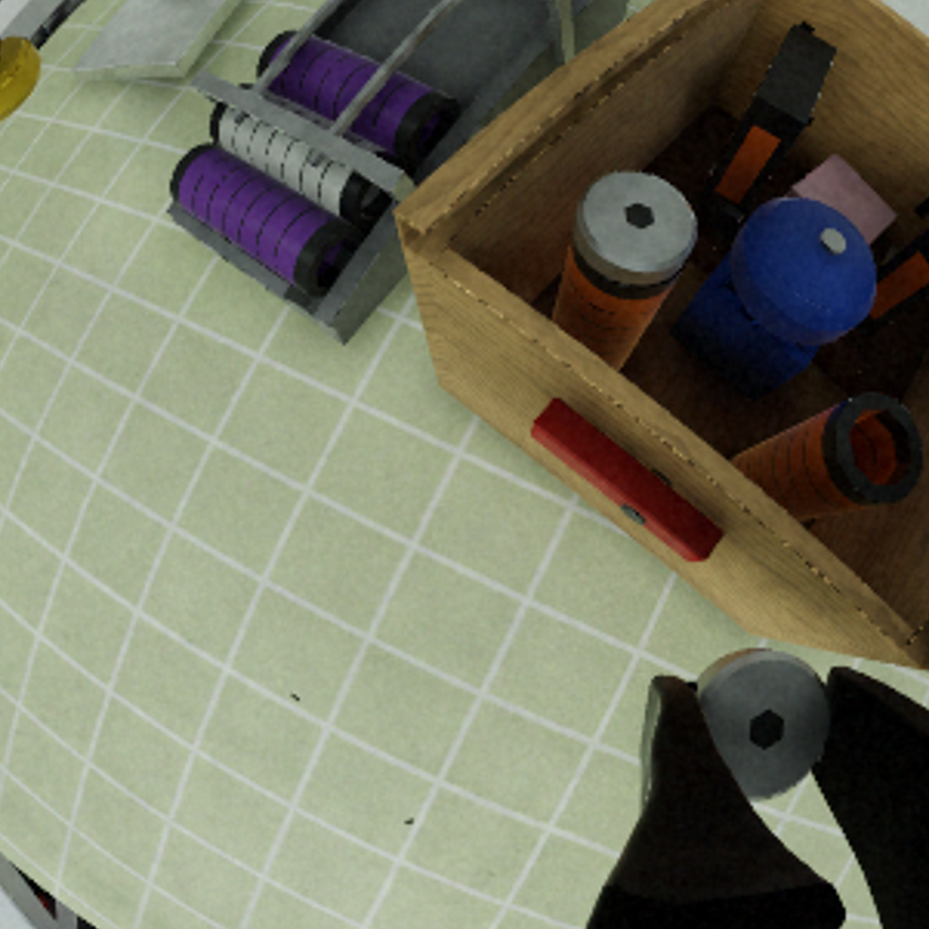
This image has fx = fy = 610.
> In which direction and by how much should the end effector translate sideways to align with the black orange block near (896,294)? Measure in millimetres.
right: 84 millimetres
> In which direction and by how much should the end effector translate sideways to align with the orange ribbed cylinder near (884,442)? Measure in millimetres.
right: 56 millimetres
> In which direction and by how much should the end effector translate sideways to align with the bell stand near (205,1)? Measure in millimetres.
left: 237 millimetres
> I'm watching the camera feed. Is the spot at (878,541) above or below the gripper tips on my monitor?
above
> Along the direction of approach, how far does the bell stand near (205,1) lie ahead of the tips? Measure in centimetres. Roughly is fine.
21 centimetres
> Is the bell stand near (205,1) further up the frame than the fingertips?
yes
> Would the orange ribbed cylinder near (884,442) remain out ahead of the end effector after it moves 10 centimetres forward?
no
